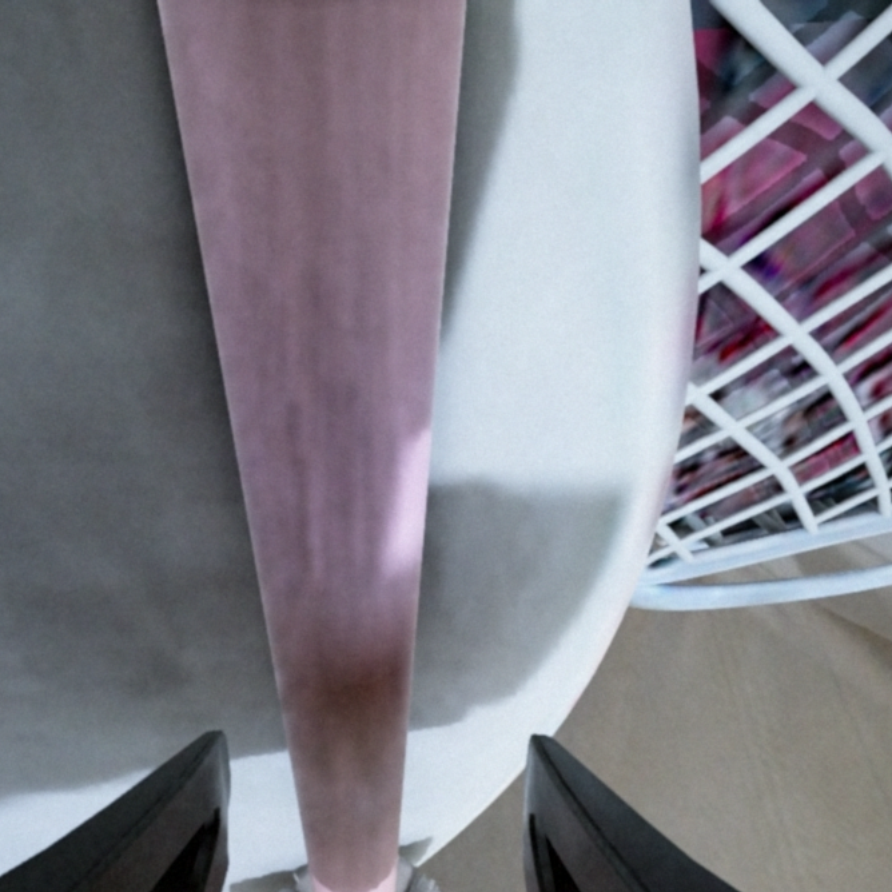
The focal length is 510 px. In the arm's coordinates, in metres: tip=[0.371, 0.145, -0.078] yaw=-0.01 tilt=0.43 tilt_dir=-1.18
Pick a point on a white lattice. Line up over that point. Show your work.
White lattice: at (835, 102)
Going straight down, the gripper lands at: (368, 735)
Gap right in the picture ~ 0.129 m
Gap up in the picture ~ 0.088 m
Picture right, in the arm's axes = (cos(yaw), sin(yaw)) = (cos(-0.01), sin(-0.01)) = (1.000, -0.010)
Picture up, in the arm's axes = (-sin(yaw), cos(yaw)) = (0.010, 1.000)
Move = gap right * picture right + gap up * picture up = 0.129 * (1.000, -0.010) + 0.088 * (0.010, 1.000) = (0.130, 0.087) m
Goal = tip + move = (0.371, 0.145) + (0.130, 0.087) = (0.501, 0.232) m
Length of the move = sqrt(0.130**2 + 0.087**2) = 0.156 m
Already lined up (within 0.02 m)? 0.156 >= 0.02, so no
